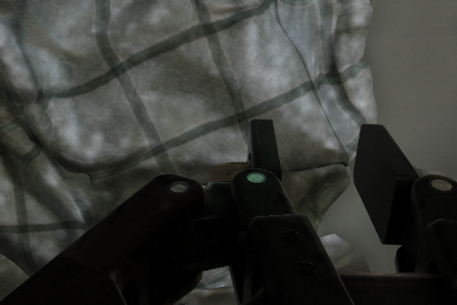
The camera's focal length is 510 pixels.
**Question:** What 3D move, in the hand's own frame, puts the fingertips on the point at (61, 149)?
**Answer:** left by 9.3 cm, down by 1.3 cm, forward by 2.3 cm

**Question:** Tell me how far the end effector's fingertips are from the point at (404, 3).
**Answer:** 7.4 cm

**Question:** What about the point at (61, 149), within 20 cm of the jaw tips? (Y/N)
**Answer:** Y

